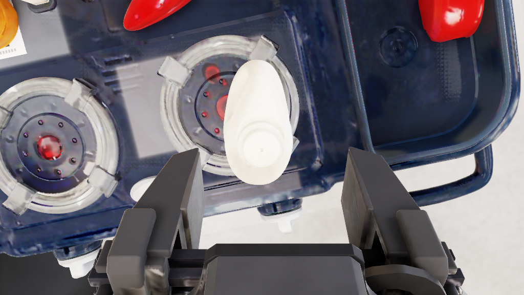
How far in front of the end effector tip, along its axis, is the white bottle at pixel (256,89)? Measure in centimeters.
Approx. 2.6 centimetres
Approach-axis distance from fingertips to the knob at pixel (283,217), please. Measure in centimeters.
Approx. 7.0 centimetres
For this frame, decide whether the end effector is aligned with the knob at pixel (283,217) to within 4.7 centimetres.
Nope
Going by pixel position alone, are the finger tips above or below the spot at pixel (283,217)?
Above
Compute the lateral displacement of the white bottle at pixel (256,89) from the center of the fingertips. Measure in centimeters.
Left: 0.6 centimetres
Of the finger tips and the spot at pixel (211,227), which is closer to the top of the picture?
The finger tips
